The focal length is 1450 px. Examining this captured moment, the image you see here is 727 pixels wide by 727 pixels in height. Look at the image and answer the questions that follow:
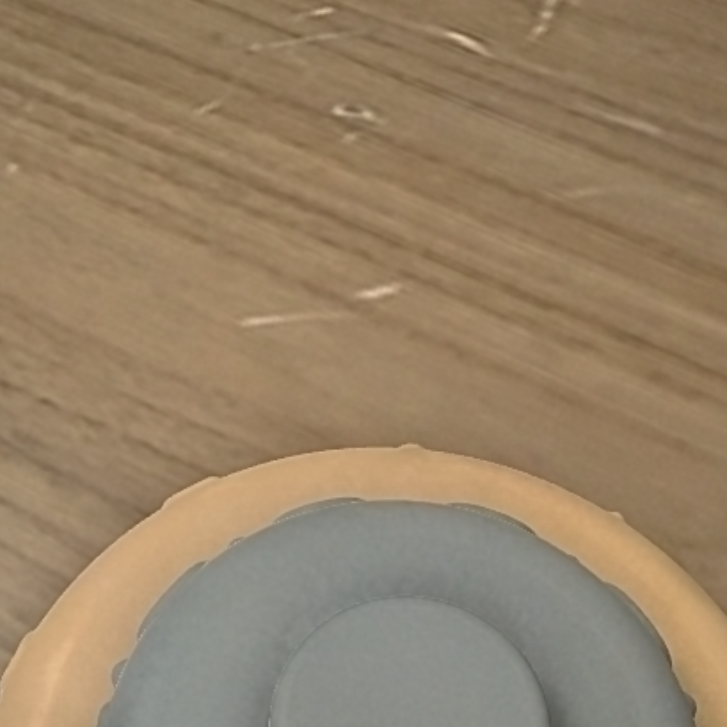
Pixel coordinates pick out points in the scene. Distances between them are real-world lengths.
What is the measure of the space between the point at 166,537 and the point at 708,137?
0.372ft

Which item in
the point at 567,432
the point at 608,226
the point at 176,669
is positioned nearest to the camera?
the point at 176,669

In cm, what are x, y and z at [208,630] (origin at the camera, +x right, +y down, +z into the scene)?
(-1.5, 2.7, 14.4)

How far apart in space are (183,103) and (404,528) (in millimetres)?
105

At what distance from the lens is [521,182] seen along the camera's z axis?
0.23 meters

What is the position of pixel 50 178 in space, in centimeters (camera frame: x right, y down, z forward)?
(-4.8, -2.9, 22.2)

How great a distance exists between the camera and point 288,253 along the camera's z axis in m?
0.22

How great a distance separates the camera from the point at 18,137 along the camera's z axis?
0.744 feet

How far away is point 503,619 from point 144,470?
67 mm

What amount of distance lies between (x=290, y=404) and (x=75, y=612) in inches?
1.94

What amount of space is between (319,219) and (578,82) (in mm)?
50

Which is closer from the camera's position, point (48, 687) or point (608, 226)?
point (48, 687)

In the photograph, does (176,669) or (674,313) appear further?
(674,313)

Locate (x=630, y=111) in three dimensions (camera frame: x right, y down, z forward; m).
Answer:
(0.042, -0.040, 0.234)

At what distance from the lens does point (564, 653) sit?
0.14 meters

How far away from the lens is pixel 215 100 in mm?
233

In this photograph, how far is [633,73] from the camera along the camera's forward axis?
9.41 inches

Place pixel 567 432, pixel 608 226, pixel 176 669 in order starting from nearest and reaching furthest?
1. pixel 176 669
2. pixel 567 432
3. pixel 608 226

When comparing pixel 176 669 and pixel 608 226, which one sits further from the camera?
pixel 608 226

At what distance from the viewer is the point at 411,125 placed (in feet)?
0.76

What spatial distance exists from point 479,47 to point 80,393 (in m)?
0.09

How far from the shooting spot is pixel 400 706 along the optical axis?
13.1 centimetres

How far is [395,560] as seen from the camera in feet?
0.49
